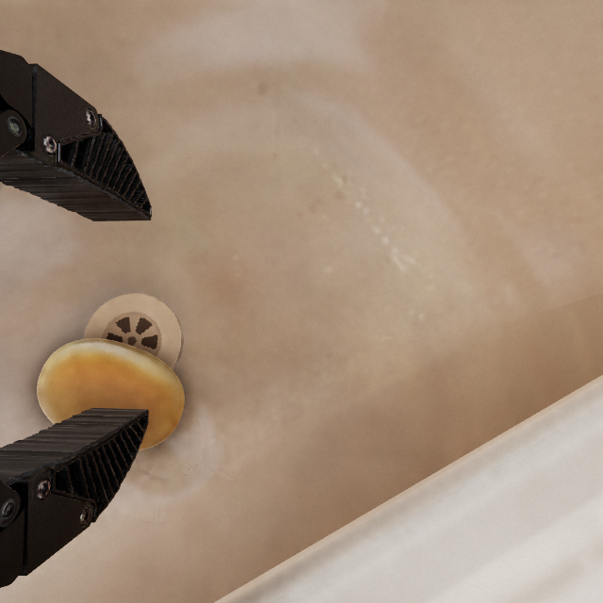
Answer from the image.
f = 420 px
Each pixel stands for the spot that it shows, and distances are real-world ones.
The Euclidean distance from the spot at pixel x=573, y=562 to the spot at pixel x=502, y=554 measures 1.1 centimeters.
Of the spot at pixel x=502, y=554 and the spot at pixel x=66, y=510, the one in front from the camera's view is the spot at pixel x=502, y=554.
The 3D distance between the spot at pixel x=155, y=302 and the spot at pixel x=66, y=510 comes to 13.9 centimeters.
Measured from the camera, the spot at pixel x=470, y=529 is 7.1 centimeters away.
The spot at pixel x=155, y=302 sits 24.7 centimeters from the camera.
